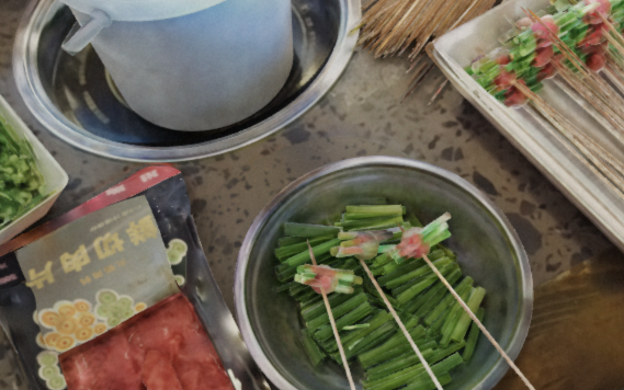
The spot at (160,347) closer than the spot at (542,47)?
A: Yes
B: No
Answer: A
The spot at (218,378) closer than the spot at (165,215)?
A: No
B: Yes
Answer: B
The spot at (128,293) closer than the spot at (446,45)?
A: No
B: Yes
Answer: B
